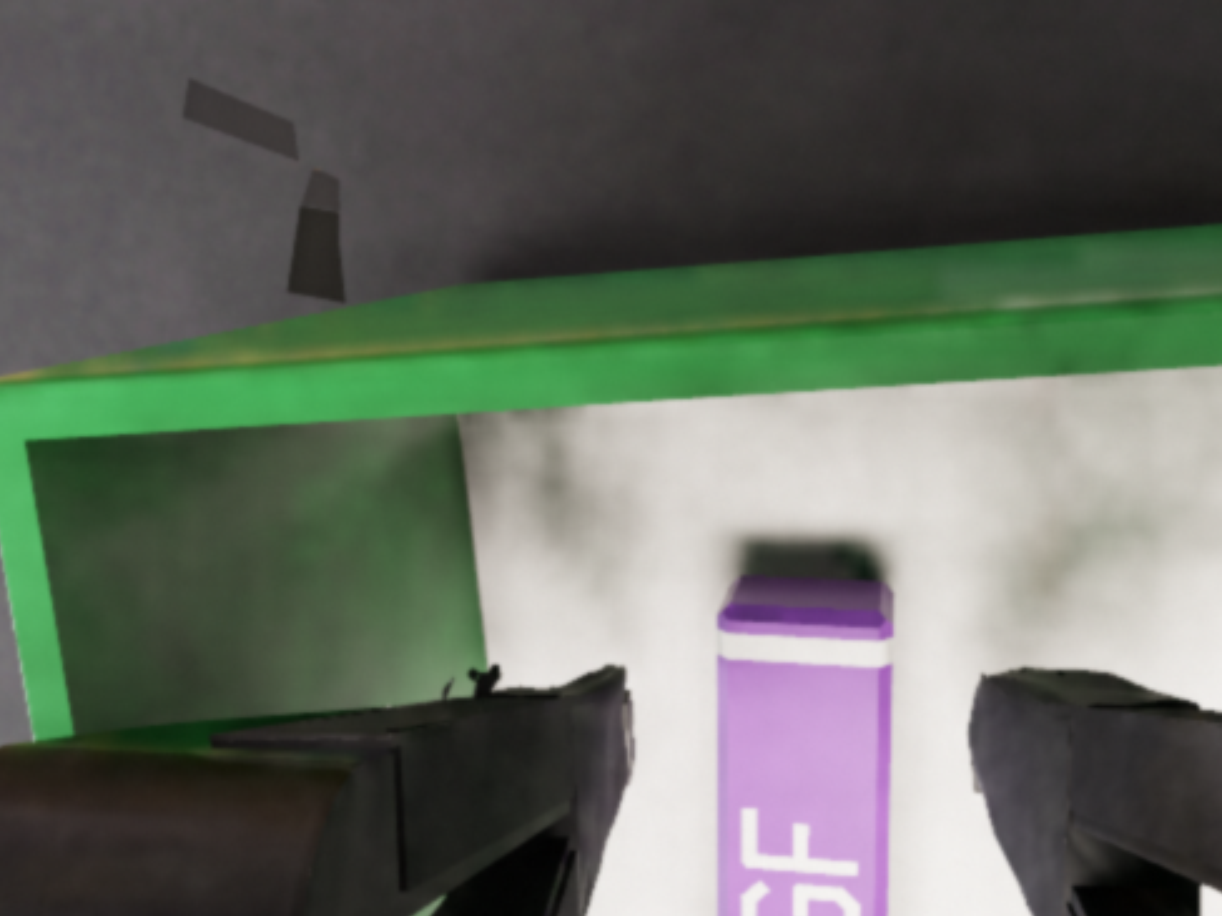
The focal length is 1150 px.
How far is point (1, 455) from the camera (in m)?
0.075
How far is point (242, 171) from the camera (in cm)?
16.0
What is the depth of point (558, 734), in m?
0.098
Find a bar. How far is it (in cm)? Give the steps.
Pixel: (791, 673)
Edge pixels: (717, 826), (890, 826)
Size in the image = 890 - 717 = 173 px
Actual size ≈ 2.0 cm
Distance = focal length · actual size / size in the image = 1150 · 2.0 / 173 = 13.3 cm
